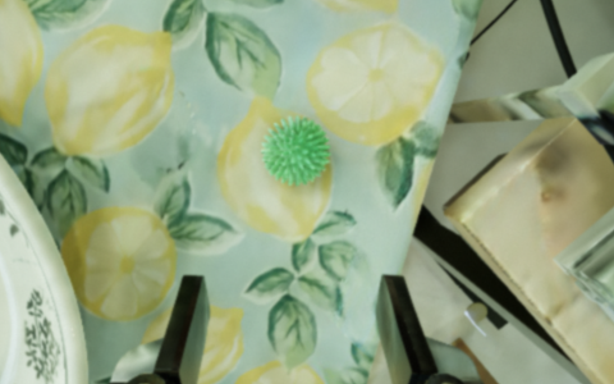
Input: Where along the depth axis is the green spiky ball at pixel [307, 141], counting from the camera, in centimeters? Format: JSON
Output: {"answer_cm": 20.0}
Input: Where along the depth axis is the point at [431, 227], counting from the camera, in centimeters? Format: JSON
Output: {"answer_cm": 83.1}
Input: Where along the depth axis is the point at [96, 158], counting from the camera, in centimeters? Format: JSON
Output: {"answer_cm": 22.7}
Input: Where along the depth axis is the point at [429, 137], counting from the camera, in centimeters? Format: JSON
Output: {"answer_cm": 23.6}
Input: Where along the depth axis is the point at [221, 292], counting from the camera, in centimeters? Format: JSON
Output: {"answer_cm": 24.5}
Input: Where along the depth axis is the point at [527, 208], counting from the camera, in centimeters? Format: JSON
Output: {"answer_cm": 24.1}
